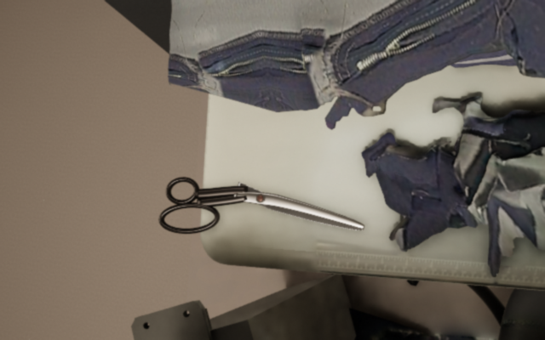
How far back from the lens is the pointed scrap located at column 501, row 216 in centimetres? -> 55.1
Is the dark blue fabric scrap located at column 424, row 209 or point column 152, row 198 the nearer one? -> dark blue fabric scrap located at column 424, row 209
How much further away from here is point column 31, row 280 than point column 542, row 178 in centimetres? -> 102.1
